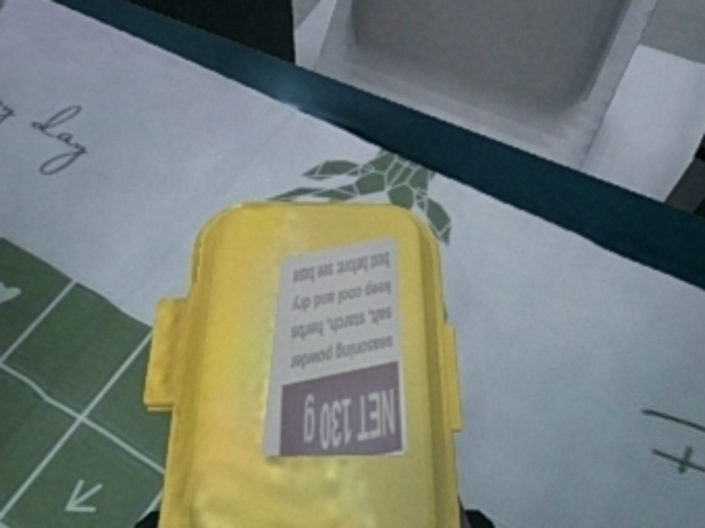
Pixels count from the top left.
What's the as-the-crow-flies distance from the spot at pixel 248,217 to the yellow-lidded box at 323,512? In inches, please. -> 2.6 inches
What's the as-the-crow-flies distance from the spot at pixel 550,319 to the spot at pixel 358,356? In inches, please. -> 7.4 inches
What's the as-the-crow-flies distance from the spot at pixel 550,132 to the spot at pixel 277,287? In inches, please. -> 18.5 inches
What's the as-the-crow-flies distance from the spot at pixel 196,109 to the spot at pixel 200,252? In inches, please. -> 9.0 inches
Compute the depth difference, the spot at pixel 200,252 minus the yellow-lidded box at 323,512. In inches, please. -> 1.4 inches
What's the camera depth reading for the spot at pixel 550,132? In inches, please. -> 22.2 inches
In this photo, does the spot at pixel 358,356 lie less than 2.7 inches from the point the shot was taken from? -> no
What's the camera's distance to the spot at pixel 550,319? In inches, please. -> 11.9 inches
